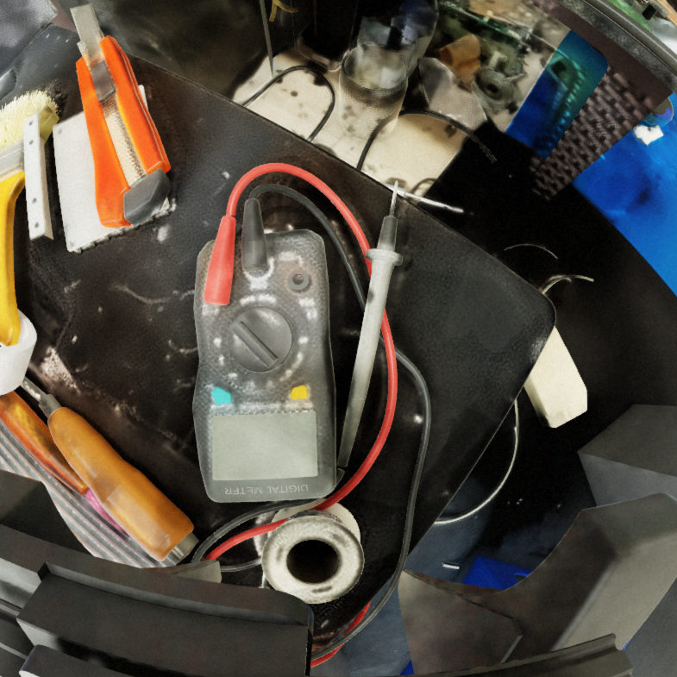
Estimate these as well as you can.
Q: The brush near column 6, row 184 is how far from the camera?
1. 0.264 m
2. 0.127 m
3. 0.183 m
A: 3
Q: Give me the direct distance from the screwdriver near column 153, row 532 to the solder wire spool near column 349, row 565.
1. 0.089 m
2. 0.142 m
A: 1
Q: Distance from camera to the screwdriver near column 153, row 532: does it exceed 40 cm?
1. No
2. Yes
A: 1
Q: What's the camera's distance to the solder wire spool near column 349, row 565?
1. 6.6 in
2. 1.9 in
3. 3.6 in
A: 1
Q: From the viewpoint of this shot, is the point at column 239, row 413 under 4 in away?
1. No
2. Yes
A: 1
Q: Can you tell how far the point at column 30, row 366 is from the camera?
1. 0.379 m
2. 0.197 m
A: 2
